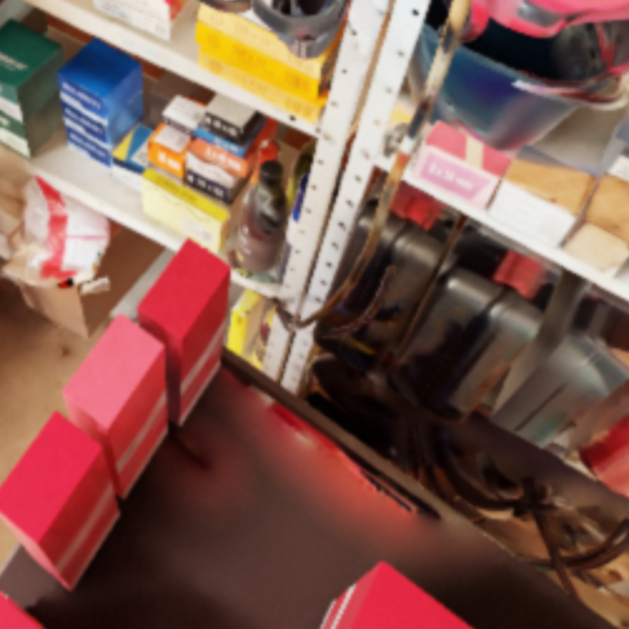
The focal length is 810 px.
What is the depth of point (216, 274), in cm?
60.8
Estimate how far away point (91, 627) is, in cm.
65.5
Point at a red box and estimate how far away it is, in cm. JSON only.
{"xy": [186, 289], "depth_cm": 60.0}
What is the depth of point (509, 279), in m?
0.90
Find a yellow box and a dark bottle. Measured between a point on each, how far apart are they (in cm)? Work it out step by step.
Yellow box: pixel (159, 196), depth: about 121.4 cm
Dark bottle: pixel (259, 211), depth: about 109.9 cm
Offset across the image: about 15.1 cm
Depth offset = 121.4 - 109.9 = 11.5 cm
Total distance = sqrt(offset across the image^2 + depth offset^2) = sqrt(15.1^2 + 11.5^2) = 19.0 cm
